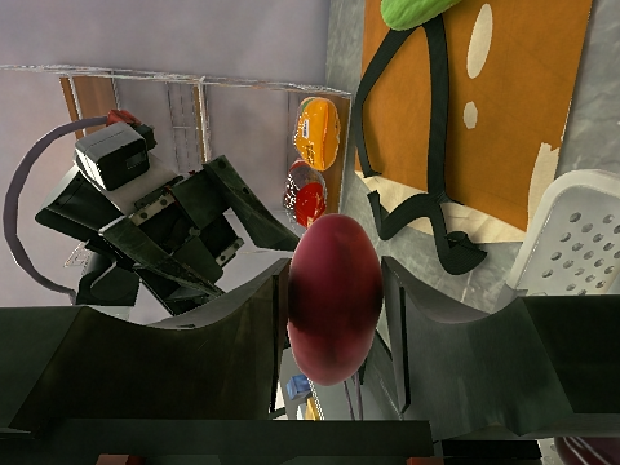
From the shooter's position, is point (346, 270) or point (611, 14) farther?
point (611, 14)

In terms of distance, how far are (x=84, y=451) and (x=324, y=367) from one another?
12.6cm

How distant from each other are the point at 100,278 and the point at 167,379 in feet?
1.196

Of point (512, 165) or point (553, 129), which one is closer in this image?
point (553, 129)

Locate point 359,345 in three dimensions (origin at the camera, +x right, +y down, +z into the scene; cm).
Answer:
(2.3, 5.1, 13.9)

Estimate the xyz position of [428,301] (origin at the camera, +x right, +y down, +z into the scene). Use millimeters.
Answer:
(34, 19, 86)

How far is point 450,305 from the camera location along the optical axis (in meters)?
0.081

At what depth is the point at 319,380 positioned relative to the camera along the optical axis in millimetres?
163

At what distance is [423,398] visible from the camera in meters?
0.082

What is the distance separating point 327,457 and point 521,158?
0.904ft

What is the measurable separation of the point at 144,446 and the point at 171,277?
239mm

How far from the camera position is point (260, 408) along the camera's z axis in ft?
0.362

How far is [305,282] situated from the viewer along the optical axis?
0.415 feet

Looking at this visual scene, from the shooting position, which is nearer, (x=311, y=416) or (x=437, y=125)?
(x=437, y=125)

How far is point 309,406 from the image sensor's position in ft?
3.789

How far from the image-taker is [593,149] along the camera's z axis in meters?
0.188

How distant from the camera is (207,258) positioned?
31.6 centimetres
